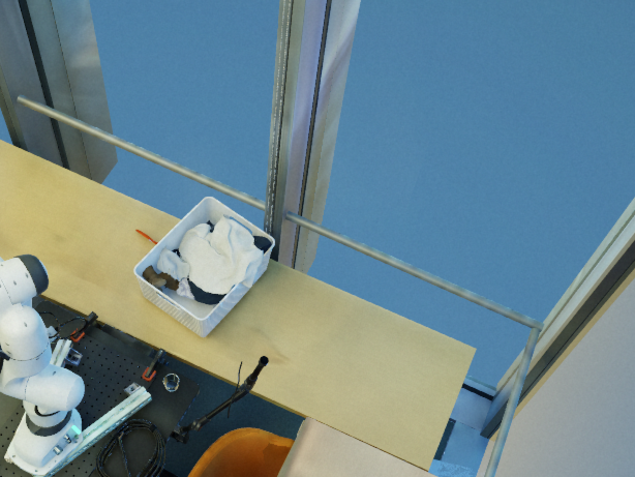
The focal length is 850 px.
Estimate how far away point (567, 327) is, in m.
2.604
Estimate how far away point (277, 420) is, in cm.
345.0
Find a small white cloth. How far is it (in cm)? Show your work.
Position in the image: (169, 267)
Edges: (159, 255), (189, 273)
Span in pixels = √((189 - 159)² + (273 - 255)²) = 35 px
Real span ≈ 11.4 cm
Distance = focal length × real span / span in pixels = 850 × 11.4 / 35 = 276.9 cm
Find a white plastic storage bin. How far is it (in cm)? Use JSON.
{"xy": [205, 321], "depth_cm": 264.0}
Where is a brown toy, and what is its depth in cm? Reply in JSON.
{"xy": [159, 281], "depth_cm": 271.7}
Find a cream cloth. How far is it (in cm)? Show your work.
Position in the image: (208, 255)
Edges: (192, 281), (250, 233)
Span in pixels = √((250 - 192)² + (281 - 233)²) = 75 px
Real span ≈ 24.4 cm
Distance = focal length × real span / span in pixels = 850 × 24.4 / 75 = 276.5 cm
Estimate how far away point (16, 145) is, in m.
3.141
